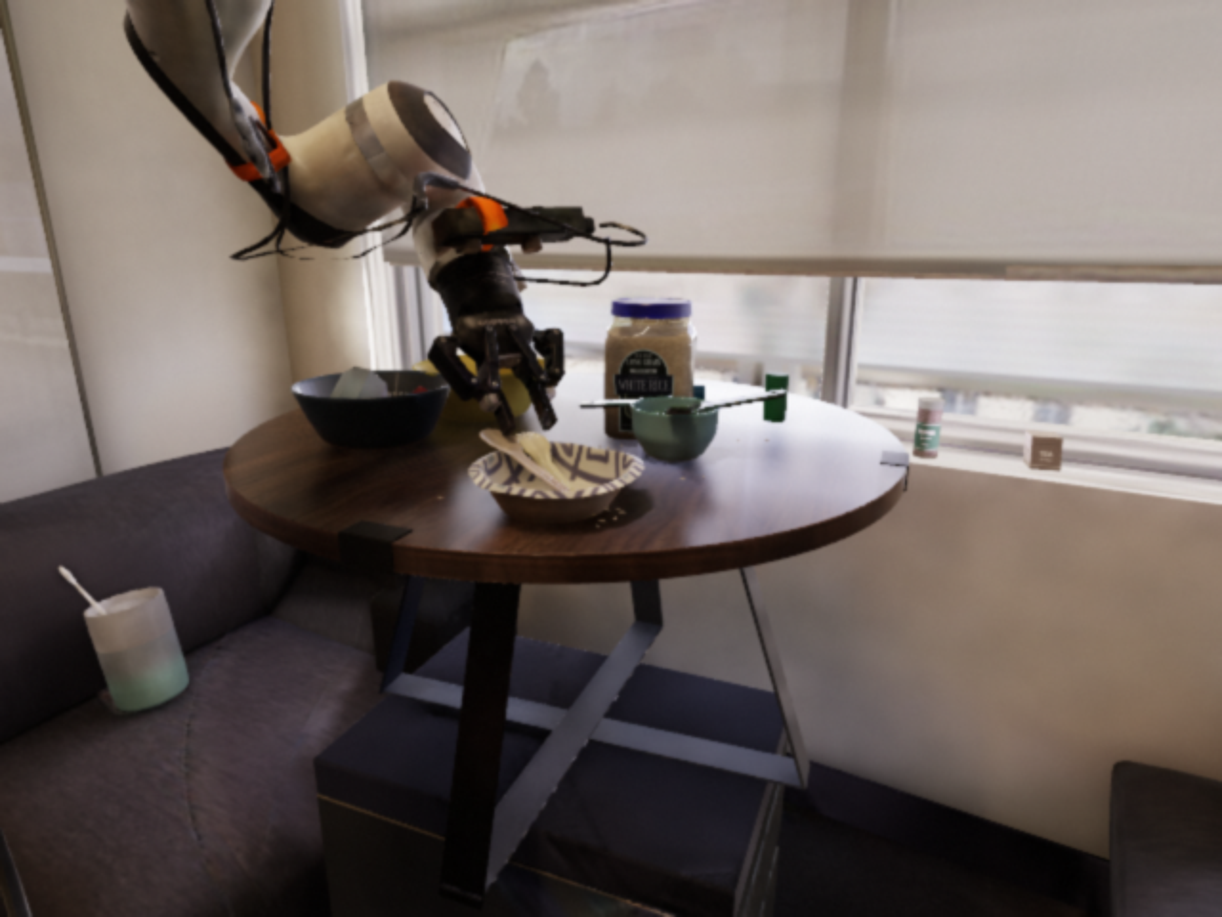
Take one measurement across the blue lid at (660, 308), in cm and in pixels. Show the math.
Real span ≈ 9.2 cm
Opposite edges: (611, 308), (693, 308)
Apparent span = 693 − 611 = 82 px
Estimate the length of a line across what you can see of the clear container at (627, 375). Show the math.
Real span ≈ 9.9 cm
Opposite edges: (605, 359), (694, 359)
Apparent span = 694 − 605 = 89 px
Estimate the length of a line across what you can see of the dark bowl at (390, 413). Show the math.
Real span ≈ 14.6 cm
Opposite edges: (301, 410), (442, 410)
Apparent span = 442 − 301 = 141 px
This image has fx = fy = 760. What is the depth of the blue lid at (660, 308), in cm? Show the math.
Distance from the camera = focal length × real span / apparent span = 760 × 9.2 / 82 = 85.3 cm
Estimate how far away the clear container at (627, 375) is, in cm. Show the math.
Distance from the camera = focal length × real span / apparent span = 760 × 9.9 / 89 = 84.5 cm
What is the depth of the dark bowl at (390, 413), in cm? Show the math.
Distance from the camera = focal length × real span / apparent span = 760 × 14.6 / 141 = 78.7 cm
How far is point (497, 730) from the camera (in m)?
0.774
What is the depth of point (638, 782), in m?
0.945
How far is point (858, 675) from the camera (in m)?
1.641
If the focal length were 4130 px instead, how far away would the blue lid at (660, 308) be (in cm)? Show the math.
Distance from the camera = focal length × real span / apparent span = 4130 × 9.2 / 82 = 463.4 cm
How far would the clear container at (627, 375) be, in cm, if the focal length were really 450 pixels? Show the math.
Distance from the camera = focal length × real span / apparent span = 450 × 9.9 / 89 = 50.1 cm
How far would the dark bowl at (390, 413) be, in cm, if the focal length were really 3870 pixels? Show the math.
Distance from the camera = focal length × real span / apparent span = 3870 × 14.6 / 141 = 400.7 cm
